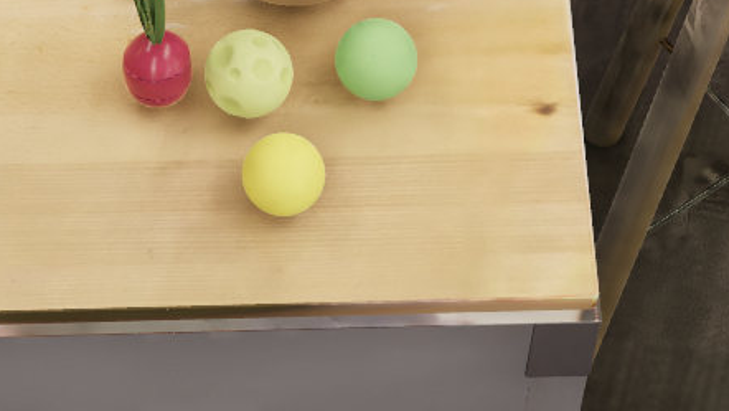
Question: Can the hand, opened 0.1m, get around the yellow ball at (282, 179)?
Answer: Yes.

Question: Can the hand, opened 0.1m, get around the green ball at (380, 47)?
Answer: Yes.

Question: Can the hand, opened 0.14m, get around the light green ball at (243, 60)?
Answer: Yes.

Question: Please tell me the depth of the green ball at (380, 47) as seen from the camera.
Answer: About 2.87m.

